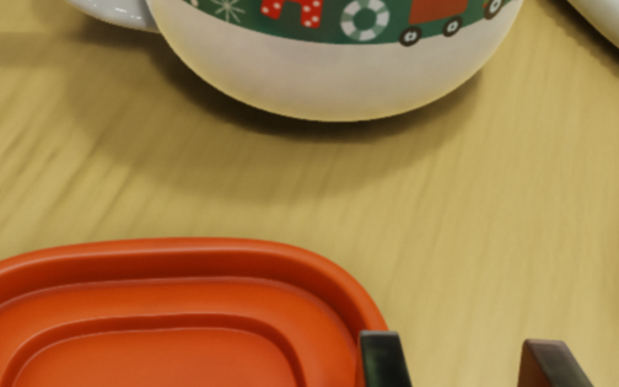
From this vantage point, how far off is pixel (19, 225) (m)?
About 0.248 meters

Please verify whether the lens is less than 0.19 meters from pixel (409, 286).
No

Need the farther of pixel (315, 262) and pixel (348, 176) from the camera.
Pixel (348, 176)

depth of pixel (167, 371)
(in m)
About 0.211 meters

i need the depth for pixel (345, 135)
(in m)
About 0.281 meters

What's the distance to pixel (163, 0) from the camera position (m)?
About 0.254 meters

